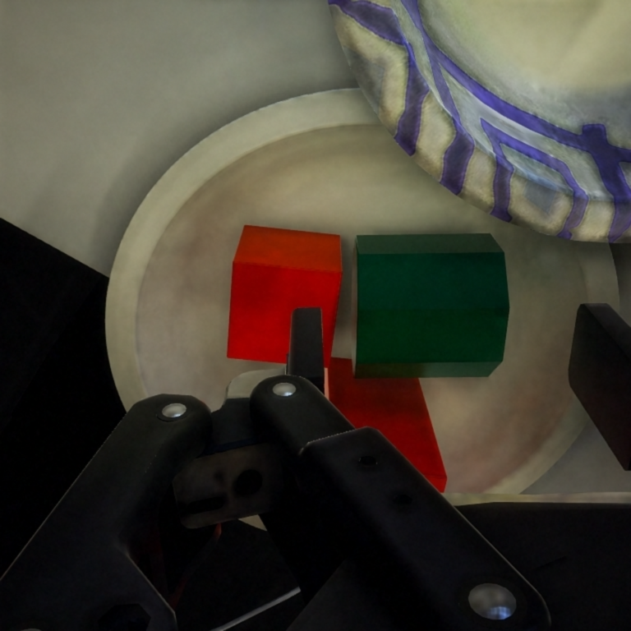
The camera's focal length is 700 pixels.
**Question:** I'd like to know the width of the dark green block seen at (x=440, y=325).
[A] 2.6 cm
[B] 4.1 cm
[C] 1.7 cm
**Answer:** B

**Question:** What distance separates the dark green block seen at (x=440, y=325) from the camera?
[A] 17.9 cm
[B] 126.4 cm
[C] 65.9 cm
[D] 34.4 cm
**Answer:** A

